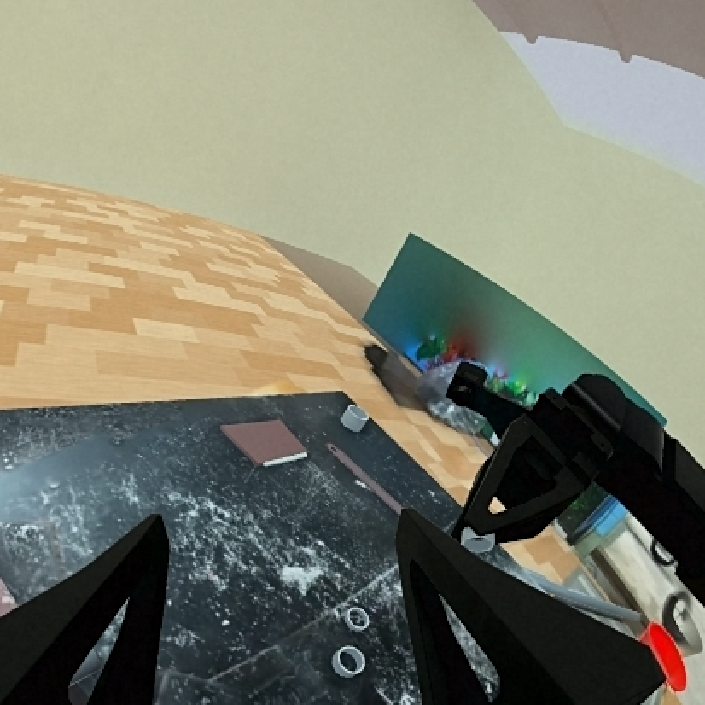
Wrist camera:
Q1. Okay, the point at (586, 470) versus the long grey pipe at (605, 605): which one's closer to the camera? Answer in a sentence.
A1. Between the point at (586, 470) and the long grey pipe at (605, 605), the one that comes first in depth is the point at (586, 470).

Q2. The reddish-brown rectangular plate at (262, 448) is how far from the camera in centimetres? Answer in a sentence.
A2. The reddish-brown rectangular plate at (262, 448) appears at a camera distance of 35.4 centimetres.

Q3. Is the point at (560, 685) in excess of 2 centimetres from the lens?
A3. Yep.

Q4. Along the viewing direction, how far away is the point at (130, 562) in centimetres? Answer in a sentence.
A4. Looking through the camera, the point at (130, 562) is about 6.9 centimetres away.

